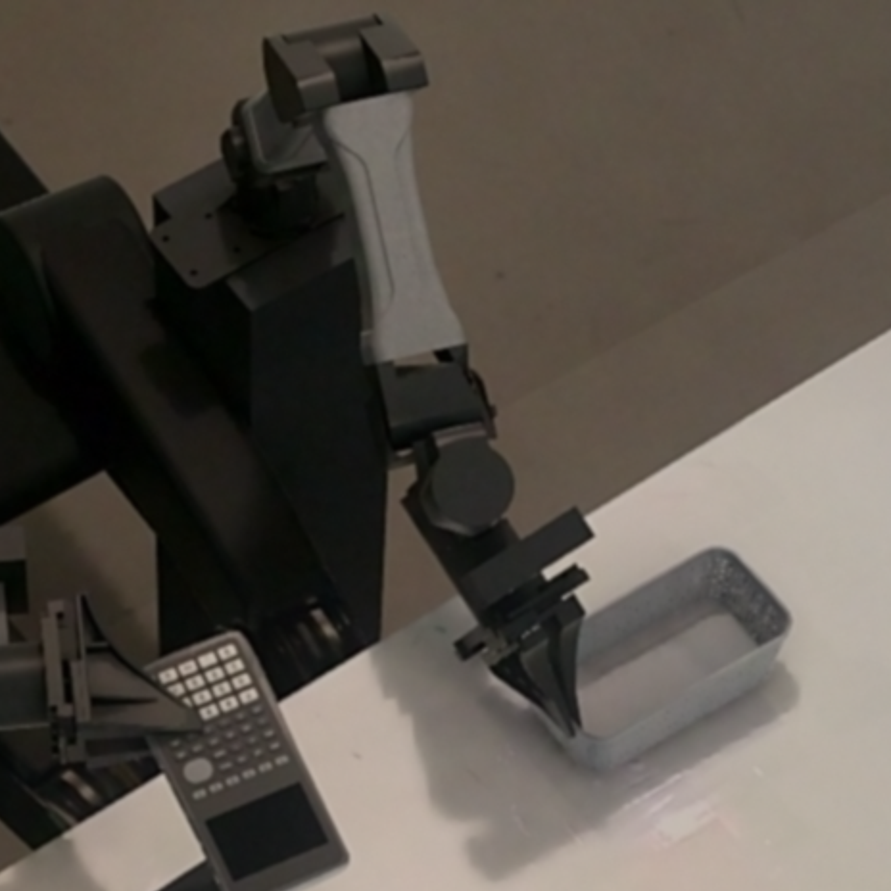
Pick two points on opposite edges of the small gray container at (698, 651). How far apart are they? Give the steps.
Real size: about 19.1 cm
Opposite edges: (543, 723), (772, 591)
Apparent size = sqrt((772 - 543)^2 + (723 - 591)^2) = 264 px
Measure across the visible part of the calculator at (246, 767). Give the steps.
Real size: about 8.8 cm
Opposite edges: (178, 800), (295, 745)
Apparent size = sqrt((295 - 178)^2 + (800 - 745)^2) = 129 px
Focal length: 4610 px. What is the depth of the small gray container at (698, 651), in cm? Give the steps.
Depth = focal length * real size / apparent size = 4610 * 19.1 / 264 = 333.5 cm
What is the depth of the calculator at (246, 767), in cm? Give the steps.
Depth = focal length * real size / apparent size = 4610 * 8.8 / 129 = 314.5 cm
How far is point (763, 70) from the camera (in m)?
4.612
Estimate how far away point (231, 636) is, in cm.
311.4
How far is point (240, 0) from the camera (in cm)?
466.8
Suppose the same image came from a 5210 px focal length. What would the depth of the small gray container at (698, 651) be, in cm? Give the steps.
Depth = focal length * real size / apparent size = 5210 * 19.1 / 264 = 376.9 cm
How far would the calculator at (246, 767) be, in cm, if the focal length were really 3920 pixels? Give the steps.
Depth = focal length * real size / apparent size = 3920 * 8.8 / 129 = 267.4 cm
